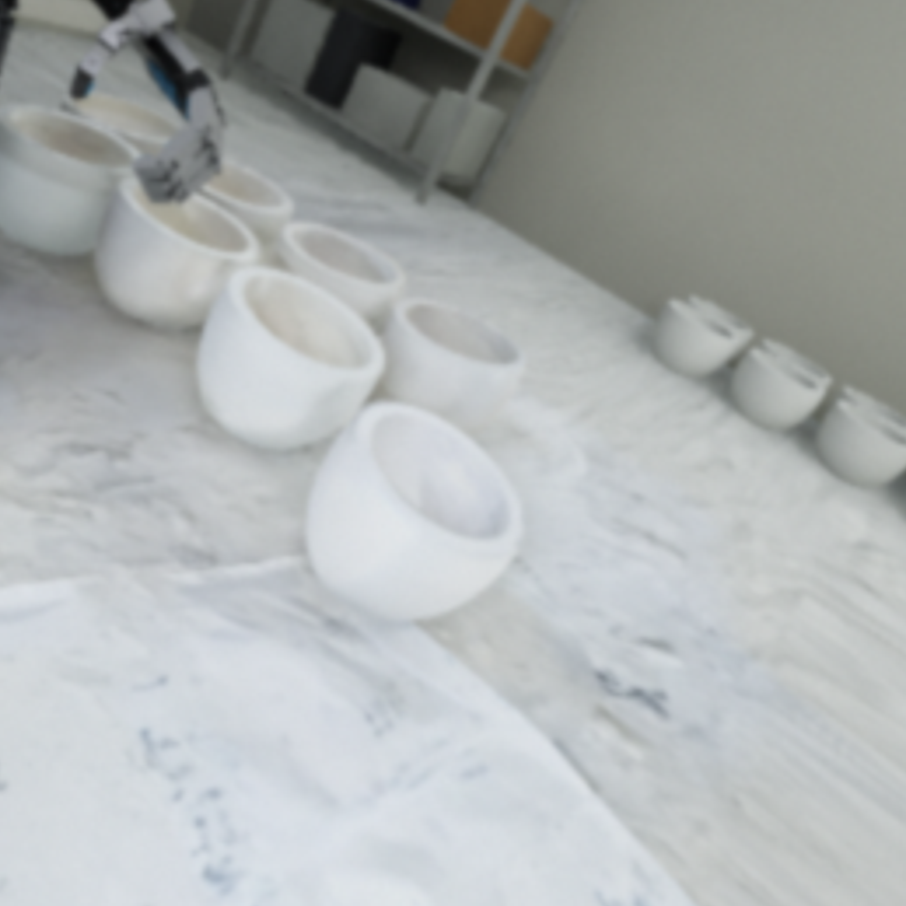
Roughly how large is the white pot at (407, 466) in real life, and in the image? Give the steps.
Real size ~ 24.1 cm
Edges: (330, 590), (477, 444)
Size in pixels = sqrt((477 - 330)**2 + (590 - 444)**2) = 207 px
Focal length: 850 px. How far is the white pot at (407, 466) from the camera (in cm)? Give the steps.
Depth = focal length * real size / size in pixels = 850 * 24.1 / 207 = 99.0 cm
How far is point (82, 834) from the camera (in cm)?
57.6
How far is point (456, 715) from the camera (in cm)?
83.5
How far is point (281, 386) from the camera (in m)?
0.992
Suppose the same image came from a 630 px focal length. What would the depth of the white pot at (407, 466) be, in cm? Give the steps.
Depth = focal length * real size / size in pixels = 630 * 24.1 / 207 = 73.3 cm
